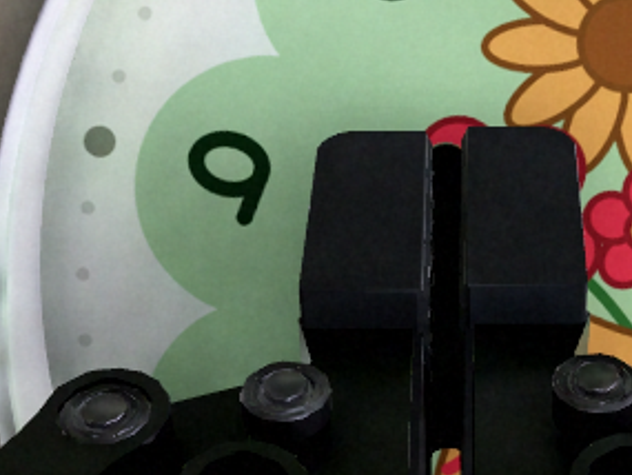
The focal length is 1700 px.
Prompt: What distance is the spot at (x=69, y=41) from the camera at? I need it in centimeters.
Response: 13.9cm

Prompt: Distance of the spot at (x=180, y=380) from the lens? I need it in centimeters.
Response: 14.8cm

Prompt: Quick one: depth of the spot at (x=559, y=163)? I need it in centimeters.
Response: 11.5cm

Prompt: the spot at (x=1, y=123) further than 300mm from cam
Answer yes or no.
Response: No

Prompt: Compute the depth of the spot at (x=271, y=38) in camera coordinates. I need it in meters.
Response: 0.142m

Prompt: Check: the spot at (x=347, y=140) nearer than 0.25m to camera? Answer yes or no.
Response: Yes

